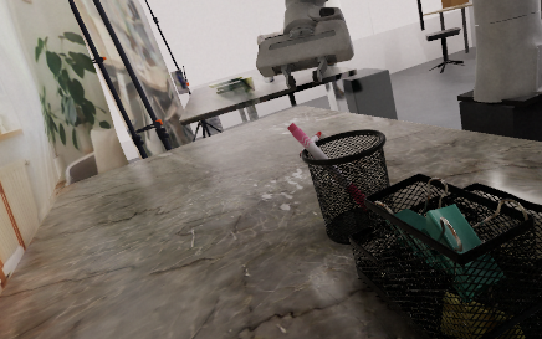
Question: What depth does the camera see the black mesh pen cup at (335, 236) at? Answer in m.
Answer: 0.418 metres

Question: closer to camera: the teal binder clip at (413, 219) or the spot at pixel (159, 188)?
Answer: the teal binder clip at (413, 219)

Question: What's the distance from my viewpoint to the spot at pixel (322, 40)? Answer in m.
Answer: 0.781 metres

Question: Estimate how far from the lens the spot at pixel (143, 271) is. Answer in m.
Answer: 0.493 metres

Question: How far away does the spot at pixel (34, 244) sit from the point where this was shot? Answer in m.
Answer: 0.723 metres

Question: Estimate depth: the spot at pixel (458, 216). Answer in m.
Answer: 0.210 metres

